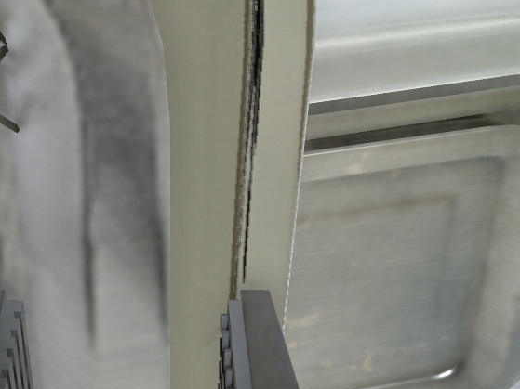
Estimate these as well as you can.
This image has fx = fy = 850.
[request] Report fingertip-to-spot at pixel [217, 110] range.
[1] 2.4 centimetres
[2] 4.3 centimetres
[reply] 2
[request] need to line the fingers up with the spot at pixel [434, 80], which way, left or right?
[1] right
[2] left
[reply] 1
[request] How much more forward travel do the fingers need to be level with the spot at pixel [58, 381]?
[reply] 1.2 centimetres
